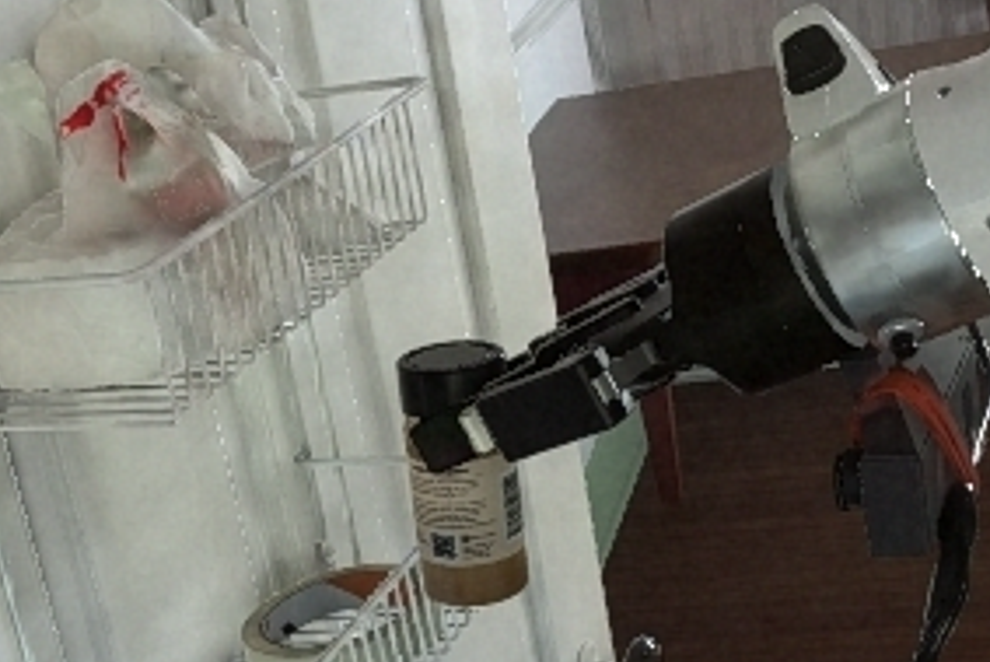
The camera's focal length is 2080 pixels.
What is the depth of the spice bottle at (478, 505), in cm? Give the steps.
True size ≈ 4.4 cm
Edge pixels: (413, 513), (520, 501)
Size in the image = √((520 - 413)² + (513 - 501)²) = 108 px
Distance = focal length × true size / size in the image = 2080 × 4.4 / 108 = 84.7 cm
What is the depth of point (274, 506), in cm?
109.6
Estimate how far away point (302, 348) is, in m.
1.119
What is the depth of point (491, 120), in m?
1.367
